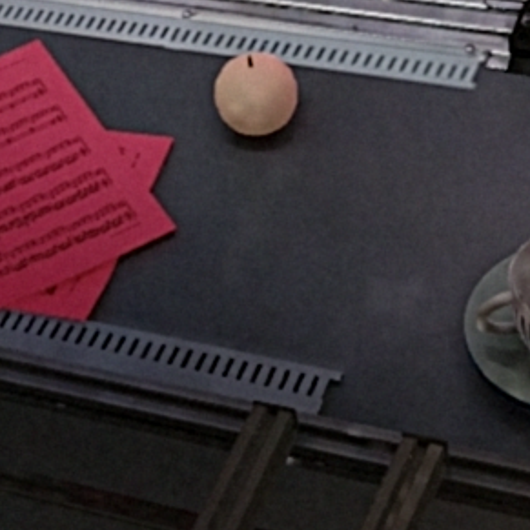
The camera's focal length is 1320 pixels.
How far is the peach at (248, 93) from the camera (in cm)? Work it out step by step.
Actual span ≈ 6.8 cm
Opposite edges: (214, 93), (296, 93)
Span in pixels = 296 - 214 = 82 px
Distance = focal length × actual span / span in pixels = 1320 × 6.8 / 82 = 109.5 cm
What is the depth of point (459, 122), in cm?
110.8
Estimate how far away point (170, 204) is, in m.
1.095
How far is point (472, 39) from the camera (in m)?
1.174
